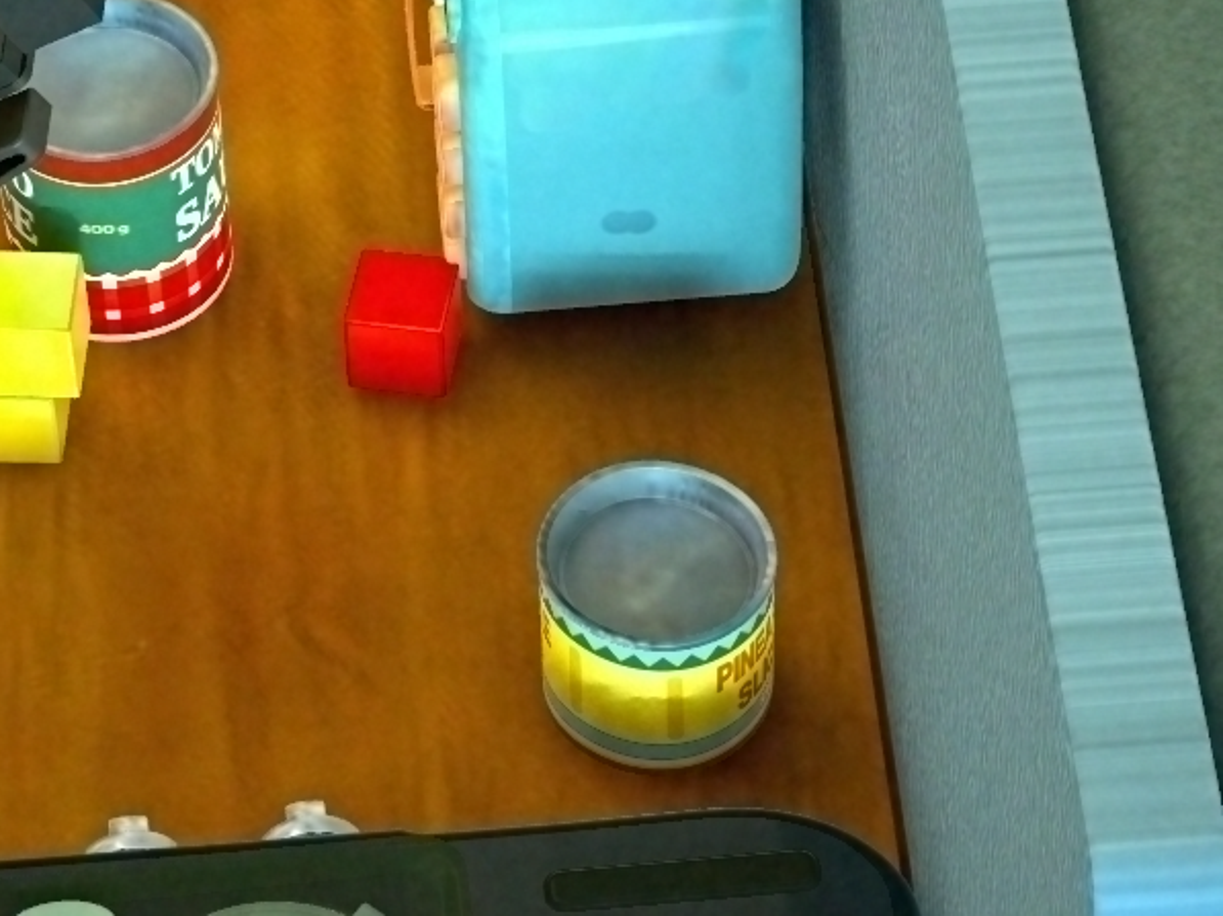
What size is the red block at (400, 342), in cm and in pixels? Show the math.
Real size ~ 4.0 cm
Edges: (395, 391), (410, 254)
Size in pixels = sqrt((410 - 395)**2 + (391 - 254)**2) = 138 px
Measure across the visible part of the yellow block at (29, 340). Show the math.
Real size ~ 4.1 cm
Edges: (28, 395), (33, 252)
Size in pixels = sqrt((33 - 28)**2 + (395 - 252)**2) = 143 px
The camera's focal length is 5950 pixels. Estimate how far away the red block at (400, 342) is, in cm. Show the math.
Depth = focal length * real size / size in pixels = 5950 * 4.0 / 138 = 172.5 cm
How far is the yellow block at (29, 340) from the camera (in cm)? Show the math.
Depth = focal length * real size / size in pixels = 5950 * 4.1 / 143 = 170.6 cm
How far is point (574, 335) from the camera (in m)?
1.75
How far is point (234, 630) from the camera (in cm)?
168.3
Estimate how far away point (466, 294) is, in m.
1.76
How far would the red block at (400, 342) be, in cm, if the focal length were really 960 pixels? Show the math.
Depth = focal length * real size / size in pixels = 960 * 4.0 / 138 = 27.8 cm
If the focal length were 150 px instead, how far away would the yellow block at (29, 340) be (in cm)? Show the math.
Depth = focal length * real size / size in pixels = 150 * 4.1 / 143 = 4.3 cm
